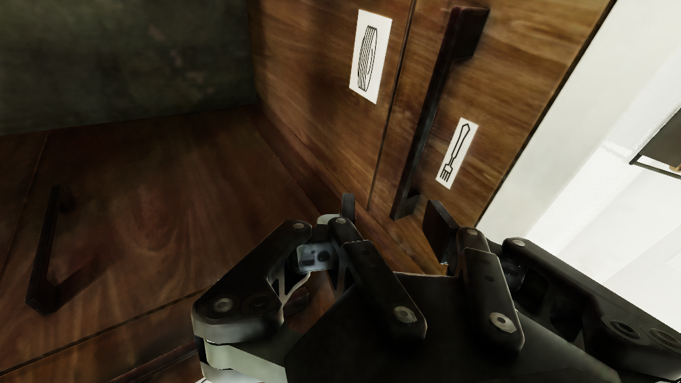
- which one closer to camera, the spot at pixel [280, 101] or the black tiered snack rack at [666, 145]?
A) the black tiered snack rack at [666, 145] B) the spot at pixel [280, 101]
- A) the black tiered snack rack at [666, 145]
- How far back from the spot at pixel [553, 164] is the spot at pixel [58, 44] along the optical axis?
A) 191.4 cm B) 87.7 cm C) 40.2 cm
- C) 40.2 cm
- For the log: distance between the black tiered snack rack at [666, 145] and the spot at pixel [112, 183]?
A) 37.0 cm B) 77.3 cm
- B) 77.3 cm
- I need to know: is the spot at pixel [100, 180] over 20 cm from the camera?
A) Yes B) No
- A) Yes
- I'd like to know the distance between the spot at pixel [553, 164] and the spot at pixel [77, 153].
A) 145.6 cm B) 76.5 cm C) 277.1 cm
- B) 76.5 cm
